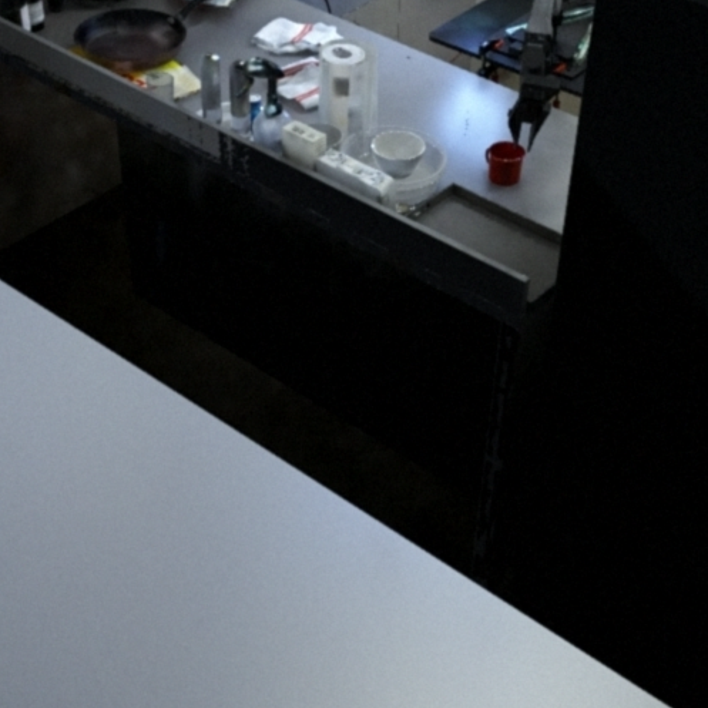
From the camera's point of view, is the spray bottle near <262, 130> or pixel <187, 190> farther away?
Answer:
pixel <187, 190>
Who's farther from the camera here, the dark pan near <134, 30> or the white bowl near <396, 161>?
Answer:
dark pan
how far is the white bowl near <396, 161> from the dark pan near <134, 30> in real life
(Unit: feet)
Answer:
3.6
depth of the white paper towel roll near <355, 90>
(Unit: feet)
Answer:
10.9
